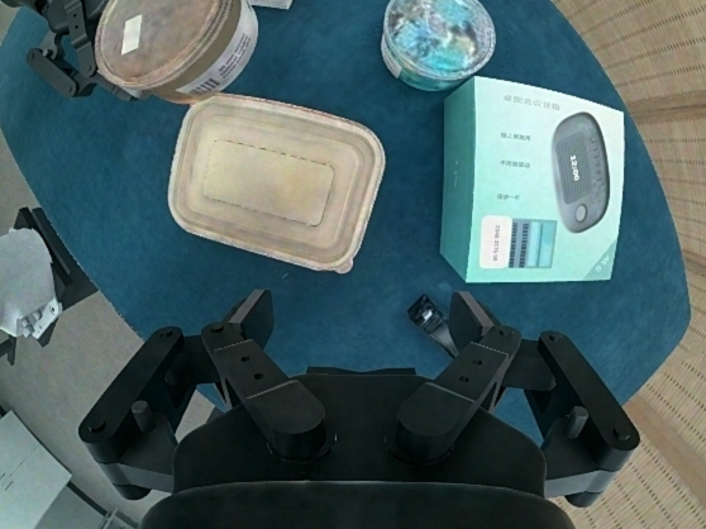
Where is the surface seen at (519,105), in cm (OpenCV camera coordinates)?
(12.9, -12.2, 19.9)

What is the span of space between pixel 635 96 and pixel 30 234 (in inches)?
56.10

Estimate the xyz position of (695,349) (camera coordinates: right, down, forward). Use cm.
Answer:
(96.6, 24.5, 48.4)

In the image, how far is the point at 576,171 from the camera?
0.21m

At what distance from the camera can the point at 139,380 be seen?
7.0cm

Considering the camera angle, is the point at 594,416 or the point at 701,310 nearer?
the point at 594,416

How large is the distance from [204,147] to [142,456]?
24.7 centimetres

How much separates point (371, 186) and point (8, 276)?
19.82 inches

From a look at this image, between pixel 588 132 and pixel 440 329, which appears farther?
pixel 440 329

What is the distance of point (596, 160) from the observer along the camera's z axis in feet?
0.68

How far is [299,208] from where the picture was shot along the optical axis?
251 mm

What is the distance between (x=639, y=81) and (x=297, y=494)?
107.6 centimetres

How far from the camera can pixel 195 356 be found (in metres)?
0.10

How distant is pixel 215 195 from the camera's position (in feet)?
0.81

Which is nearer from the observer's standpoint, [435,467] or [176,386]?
[435,467]

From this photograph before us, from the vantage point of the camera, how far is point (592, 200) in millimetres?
217

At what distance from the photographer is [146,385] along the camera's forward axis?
6.9 cm

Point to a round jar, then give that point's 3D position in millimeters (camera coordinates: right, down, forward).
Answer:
(216, 62), at (-72, -107, 133)
